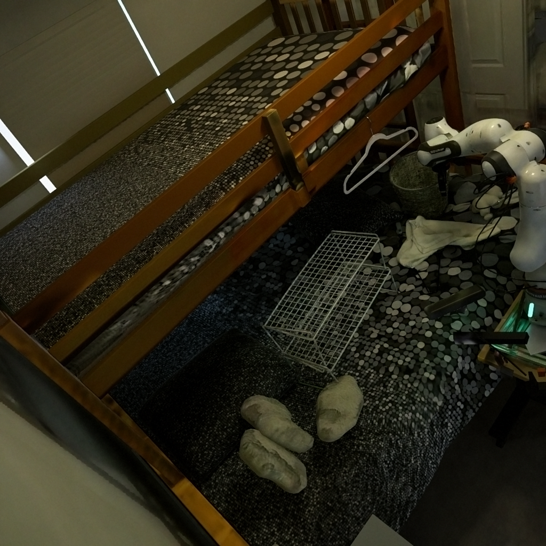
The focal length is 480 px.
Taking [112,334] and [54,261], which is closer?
[112,334]

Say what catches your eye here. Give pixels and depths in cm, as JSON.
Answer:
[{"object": "clothes hanger", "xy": [375, 137], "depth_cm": 200.1}, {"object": "dark speckled pillow", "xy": [191, 433], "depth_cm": 189.7}, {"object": "white wire shelf rack", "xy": [283, 354], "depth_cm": 198.7}]

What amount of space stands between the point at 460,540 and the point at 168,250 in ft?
5.875

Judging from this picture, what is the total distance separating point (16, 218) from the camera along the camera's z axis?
7.007ft

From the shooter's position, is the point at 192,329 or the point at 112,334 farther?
the point at 192,329

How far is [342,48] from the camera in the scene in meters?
1.753

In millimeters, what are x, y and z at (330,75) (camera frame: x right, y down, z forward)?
(209, -711, 1745)

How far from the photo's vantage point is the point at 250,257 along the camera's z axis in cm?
279.7

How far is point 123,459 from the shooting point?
7.706 feet

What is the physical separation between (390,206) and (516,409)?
3.786 ft

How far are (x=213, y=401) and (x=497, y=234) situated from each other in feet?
4.834

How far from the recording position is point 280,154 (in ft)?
5.458

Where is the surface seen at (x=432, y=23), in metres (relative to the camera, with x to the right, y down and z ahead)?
(0.674, -1.058, 2.047)

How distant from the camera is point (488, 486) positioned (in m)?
2.220

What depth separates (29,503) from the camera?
829 mm

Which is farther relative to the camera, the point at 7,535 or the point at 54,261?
the point at 54,261

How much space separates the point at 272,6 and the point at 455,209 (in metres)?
1.510

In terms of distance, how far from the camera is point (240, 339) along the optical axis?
2.190 metres
